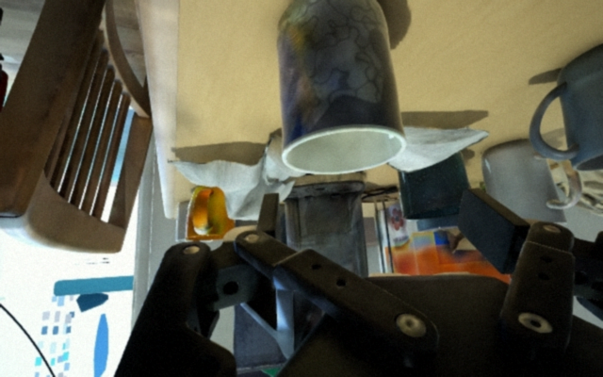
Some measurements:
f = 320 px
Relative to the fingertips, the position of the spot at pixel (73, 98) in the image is higher.
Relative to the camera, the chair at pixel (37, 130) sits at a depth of 290 mm.
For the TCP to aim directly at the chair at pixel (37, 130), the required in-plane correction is 268 mm to the left and 6 mm up.
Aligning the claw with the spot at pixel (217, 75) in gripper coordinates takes 100 mm to the left and 53 mm up.
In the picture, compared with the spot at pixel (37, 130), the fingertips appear lower.
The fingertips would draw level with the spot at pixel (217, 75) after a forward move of 136 mm.
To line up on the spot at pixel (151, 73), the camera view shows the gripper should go up.
